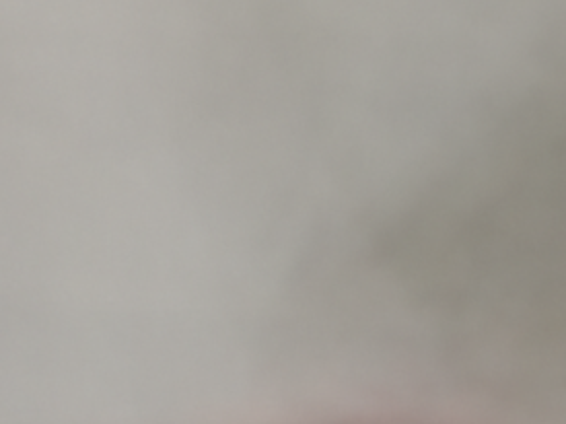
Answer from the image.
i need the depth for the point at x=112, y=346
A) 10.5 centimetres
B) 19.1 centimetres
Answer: A) 10.5 centimetres
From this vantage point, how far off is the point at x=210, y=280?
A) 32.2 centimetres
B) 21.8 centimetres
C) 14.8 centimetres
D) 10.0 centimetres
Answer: D) 10.0 centimetres
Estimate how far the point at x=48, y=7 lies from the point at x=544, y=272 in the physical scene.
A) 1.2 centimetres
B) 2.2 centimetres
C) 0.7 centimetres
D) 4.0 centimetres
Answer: D) 4.0 centimetres
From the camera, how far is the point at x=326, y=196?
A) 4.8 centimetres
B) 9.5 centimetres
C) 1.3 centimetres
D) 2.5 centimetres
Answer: B) 9.5 centimetres
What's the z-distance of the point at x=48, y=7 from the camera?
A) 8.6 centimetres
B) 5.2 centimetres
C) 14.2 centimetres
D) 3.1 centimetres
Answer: A) 8.6 centimetres
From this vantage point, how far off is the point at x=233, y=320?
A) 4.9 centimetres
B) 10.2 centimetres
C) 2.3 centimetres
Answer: B) 10.2 centimetres
